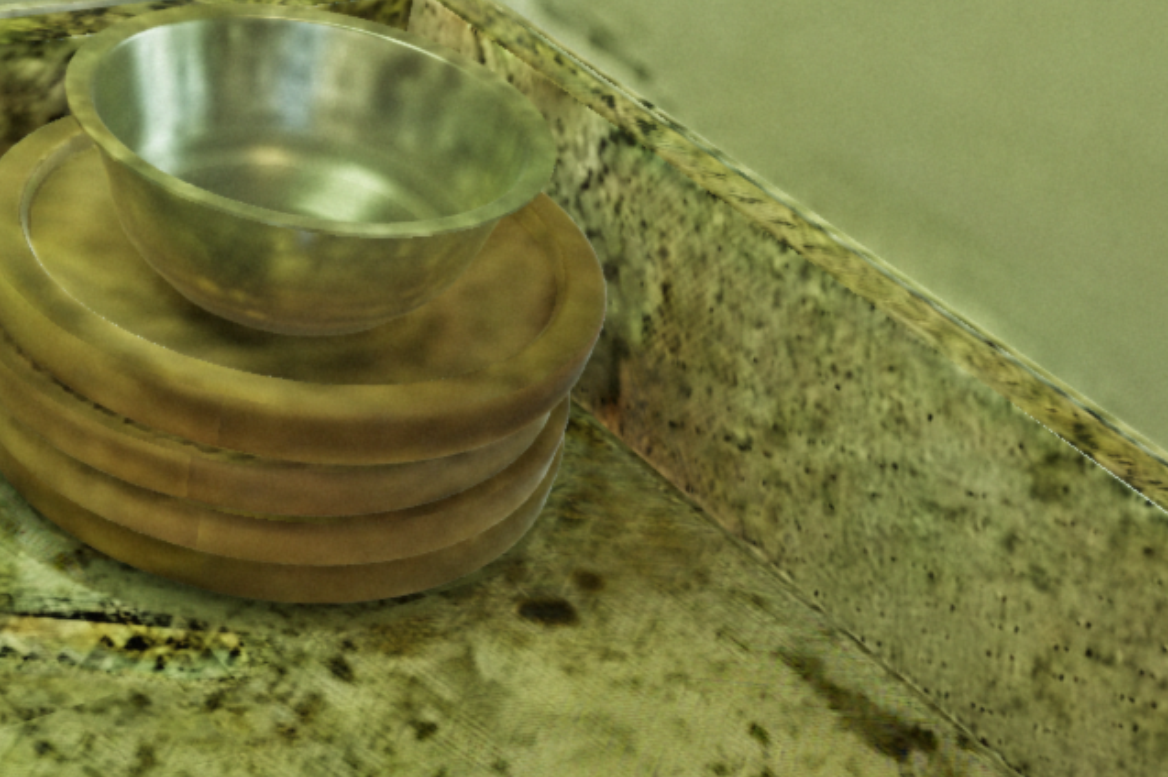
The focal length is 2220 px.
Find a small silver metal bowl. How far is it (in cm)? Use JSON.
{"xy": [277, 151], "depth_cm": 68.6}
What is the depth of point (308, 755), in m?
0.59
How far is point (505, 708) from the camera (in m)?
0.62
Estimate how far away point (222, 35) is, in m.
0.67
